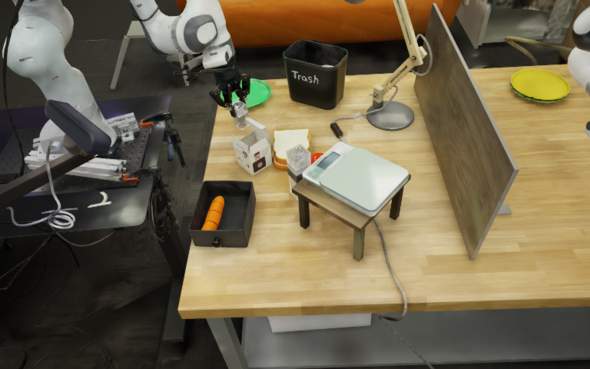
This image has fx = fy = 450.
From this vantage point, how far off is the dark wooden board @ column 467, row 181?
106.4 cm

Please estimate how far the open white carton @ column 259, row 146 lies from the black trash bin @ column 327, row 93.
32.8 cm

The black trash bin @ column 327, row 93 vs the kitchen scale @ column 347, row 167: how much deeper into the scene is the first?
38.3 cm

